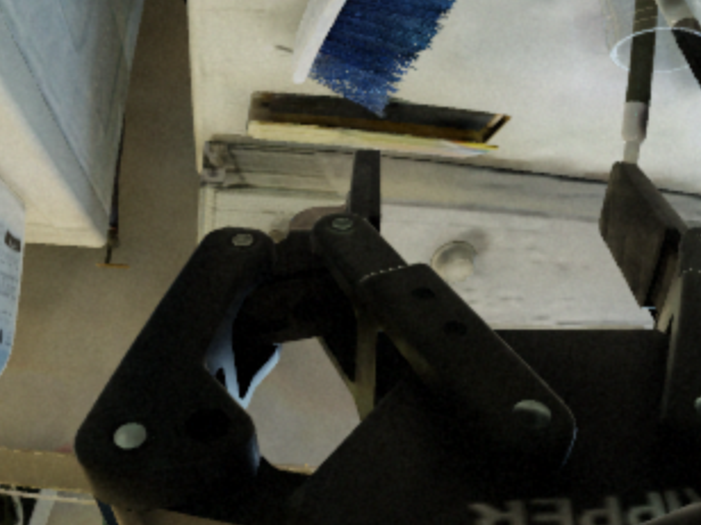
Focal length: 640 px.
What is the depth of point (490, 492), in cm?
7.1
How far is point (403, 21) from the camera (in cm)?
33.6
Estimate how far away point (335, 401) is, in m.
0.981
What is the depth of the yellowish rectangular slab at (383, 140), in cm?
55.9
